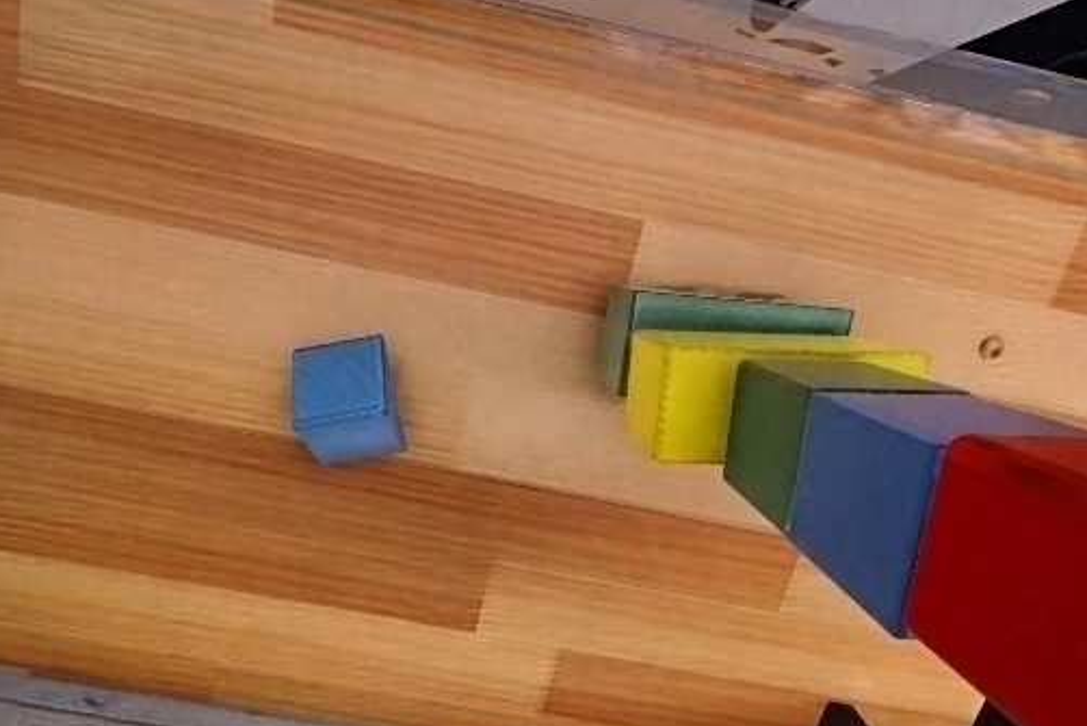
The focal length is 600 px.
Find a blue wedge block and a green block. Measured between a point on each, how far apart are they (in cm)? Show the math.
Blue wedge block: at (338, 419), depth ≈ 17.7 cm
Green block: at (754, 412), depth ≈ 12.5 cm
Offset in the image plane ≈ 9.8 cm
Depth offset = 17.7 − 12.5 = 5.2 cm
Straight-line distance = √(offset in the image plane² + depth offset²) = √(9.8² + 5.2²) = 11.1 cm
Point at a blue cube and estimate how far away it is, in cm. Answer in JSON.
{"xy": [843, 482], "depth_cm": 9.5}
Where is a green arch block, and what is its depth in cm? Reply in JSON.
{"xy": [680, 310], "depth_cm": 16.0}
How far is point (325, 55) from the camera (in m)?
0.171
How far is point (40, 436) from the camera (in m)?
0.198
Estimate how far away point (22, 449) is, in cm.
19.9
